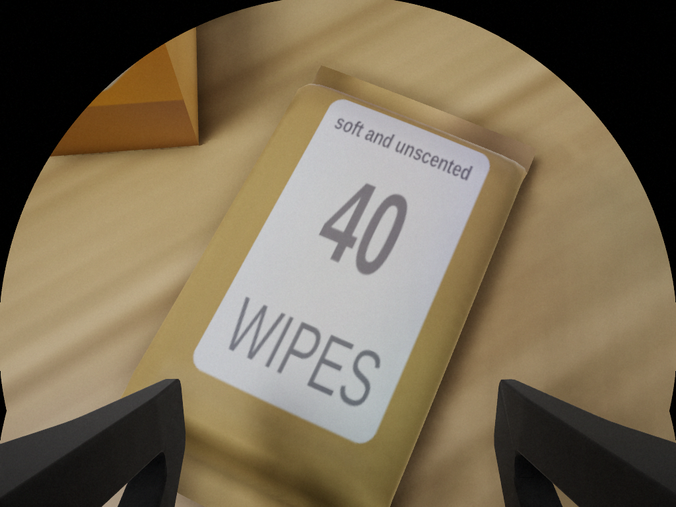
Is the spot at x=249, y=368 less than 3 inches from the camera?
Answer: no
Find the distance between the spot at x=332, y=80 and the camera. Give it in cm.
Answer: approx. 22.8 centimetres
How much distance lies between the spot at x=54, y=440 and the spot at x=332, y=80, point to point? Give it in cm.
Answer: approx. 16.5 centimetres
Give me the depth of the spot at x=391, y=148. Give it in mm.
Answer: approx. 197 millimetres
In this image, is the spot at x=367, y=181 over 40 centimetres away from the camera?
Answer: no
